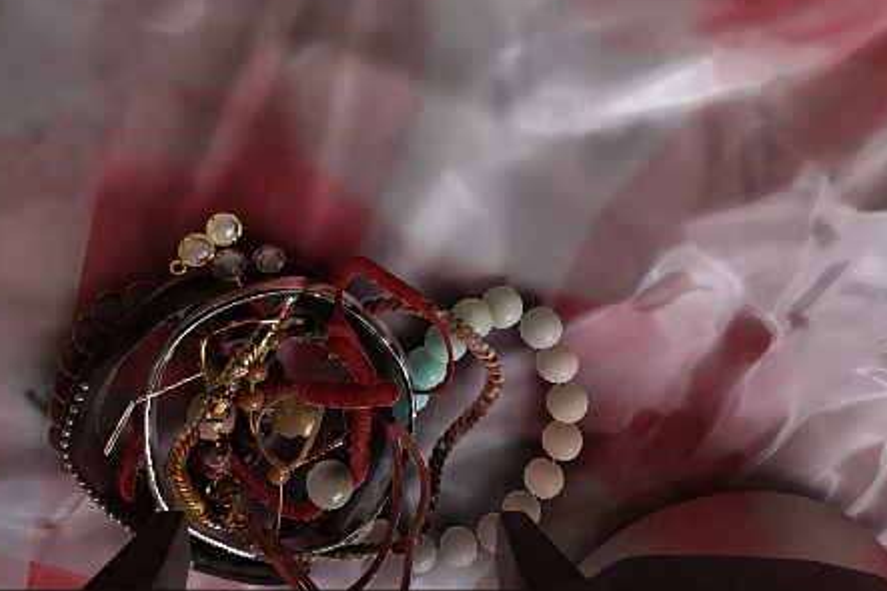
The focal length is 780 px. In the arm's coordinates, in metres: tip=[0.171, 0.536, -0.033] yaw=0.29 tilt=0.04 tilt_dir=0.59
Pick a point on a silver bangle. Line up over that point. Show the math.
Silver bangle: at (203, 313)
Where the gripper would land: (339, 362)
Offset right in the image ≈ -0.026 m
Offset up in the image ≈ 0.024 m
Image right, in the arm's axes = (cos(yaw), sin(yaw)) = (cos(0.29), sin(0.29)) = (0.958, 0.286)
Image up, in the arm's axes = (-sin(yaw), cos(yaw)) = (-0.286, 0.958)
Move = offset right × image right + offset up × image up = -0.026 × (0.958, 0.286) + 0.024 × (-0.286, 0.958) = (-0.032, 0.016) m
Target = tip + move = (0.171, 0.536) + (-0.032, 0.016) = (0.139, 0.552) m
Length of the move = √((-0.032)² + 0.016²) = 0.036 m
Lined up before the move (within 0.02 m)? 0.036 ≥ 0.02, so no
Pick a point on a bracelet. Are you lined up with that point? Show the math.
Bracelet: at (233, 331)
Where the gripper would land: (339, 362)
Offset right in the image ≈ -0.022 m
Offset up in the image ≈ 0.015 m
Image right, in the arm's axes = (cos(yaw), sin(yaw)) = (cos(0.29), sin(0.29)) = (0.958, 0.286)
Image up, in the arm's axes = (-sin(yaw), cos(yaw)) = (-0.286, 0.958)
Move = offset right × image right + offset up × image up = -0.022 × (0.958, 0.286) + 0.015 × (-0.286, 0.958) = (-0.025, 0.008) m
Target = tip + move = (0.171, 0.536) + (-0.025, 0.008) = (0.146, 0.544) m
Length of the move = √((-0.025)² + 0.008²) = 0.026 m
Lined up (within 0.02 m)? 0.026 ≥ 0.02, so no
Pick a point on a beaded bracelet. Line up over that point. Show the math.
Beaded bracelet: at (549, 361)
Where the gripper would land: (339, 362)
Offset right in the image ≈ 0.047 m
Offset up in the image ≈ 0.004 m
Image right, in the arm's axes = (cos(yaw), sin(yaw)) = (cos(0.29), sin(0.29)) = (0.958, 0.286)
Image up, in the arm's axes = (-sin(yaw), cos(yaw)) = (-0.286, 0.958)
Move = offset right × image right + offset up × image up = 0.047 × (0.958, 0.286) + 0.004 × (-0.286, 0.958) = (0.044, 0.017) m
Target = tip + move = (0.171, 0.536) + (0.044, 0.017) = (0.215, 0.553) m
Length of the move = √(0.044² + 0.017²) = 0.047 m
Lined up before the move (within 0.02 m)? 0.047 ≥ 0.02, so no
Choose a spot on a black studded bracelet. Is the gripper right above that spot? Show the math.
Black studded bracelet: at (101, 477)
Where the gripper would land: (339, 362)
Offset right in the image ≈ -0.053 m
Offset up in the image ≈ -0.022 m
Image right, in the arm's axes = (cos(yaw), sin(yaw)) = (cos(0.29), sin(0.29)) = (0.958, 0.286)
Image up, in the arm's axes = (-sin(yaw), cos(yaw)) = (-0.286, 0.958)
Move = offset right × image right + offset up × image up = -0.053 × (0.958, 0.286) + (-0.022) × (-0.286, 0.958) = (-0.044, -0.036) m
Target = tip + move = (0.171, 0.536) + (-0.044, -0.036) = (0.127, 0.500) m
Length of the move = √((-0.044)² + (-0.036)²) = 0.057 m
Lined up (within 0.02 m)? 0.057 ≥ 0.02, so no
